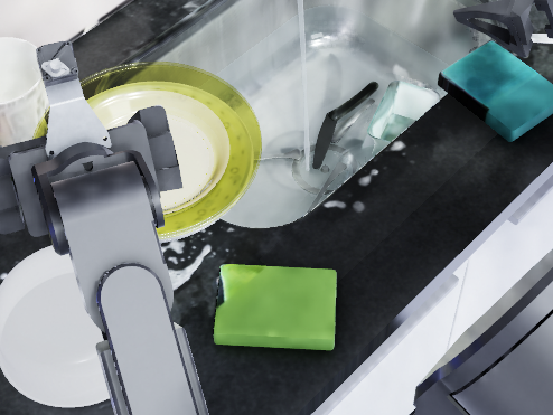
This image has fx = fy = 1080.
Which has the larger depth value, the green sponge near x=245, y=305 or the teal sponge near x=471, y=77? the teal sponge
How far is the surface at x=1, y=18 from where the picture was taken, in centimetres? 115.7 centimetres
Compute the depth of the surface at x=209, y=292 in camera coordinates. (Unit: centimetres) 104.4 centimetres
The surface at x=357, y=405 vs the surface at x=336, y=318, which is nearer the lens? the surface at x=336, y=318
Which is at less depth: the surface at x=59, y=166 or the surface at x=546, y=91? the surface at x=59, y=166
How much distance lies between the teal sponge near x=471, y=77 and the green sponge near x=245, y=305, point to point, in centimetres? 38.2 centimetres
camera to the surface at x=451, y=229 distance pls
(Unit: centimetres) 108.8 centimetres
